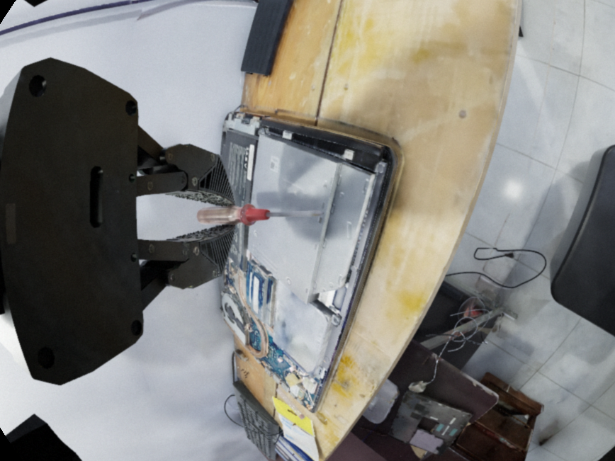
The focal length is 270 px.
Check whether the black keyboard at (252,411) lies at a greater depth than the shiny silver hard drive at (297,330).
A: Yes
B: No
A
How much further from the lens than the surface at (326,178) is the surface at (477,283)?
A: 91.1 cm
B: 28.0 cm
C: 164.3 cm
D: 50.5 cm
A
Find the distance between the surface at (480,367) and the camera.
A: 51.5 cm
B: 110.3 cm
B
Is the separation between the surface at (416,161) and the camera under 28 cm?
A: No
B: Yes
B
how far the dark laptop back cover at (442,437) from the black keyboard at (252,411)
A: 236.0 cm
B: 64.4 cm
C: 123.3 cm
B
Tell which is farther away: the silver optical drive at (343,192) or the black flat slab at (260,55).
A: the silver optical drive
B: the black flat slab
B
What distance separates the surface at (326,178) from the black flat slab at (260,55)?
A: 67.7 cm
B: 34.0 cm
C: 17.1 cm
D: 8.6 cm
C
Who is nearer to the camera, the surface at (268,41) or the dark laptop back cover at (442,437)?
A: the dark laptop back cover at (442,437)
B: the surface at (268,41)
B
